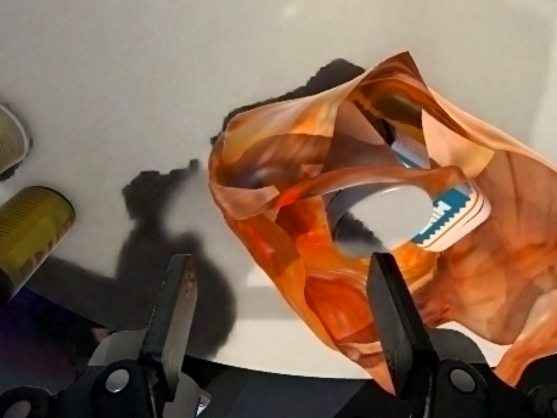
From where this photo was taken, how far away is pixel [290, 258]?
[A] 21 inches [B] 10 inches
B
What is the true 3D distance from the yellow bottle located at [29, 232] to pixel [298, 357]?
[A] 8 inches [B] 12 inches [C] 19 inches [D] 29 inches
B
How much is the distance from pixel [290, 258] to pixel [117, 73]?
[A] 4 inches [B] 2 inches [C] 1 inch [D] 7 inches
D
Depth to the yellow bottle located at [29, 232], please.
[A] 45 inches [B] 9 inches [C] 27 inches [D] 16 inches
B
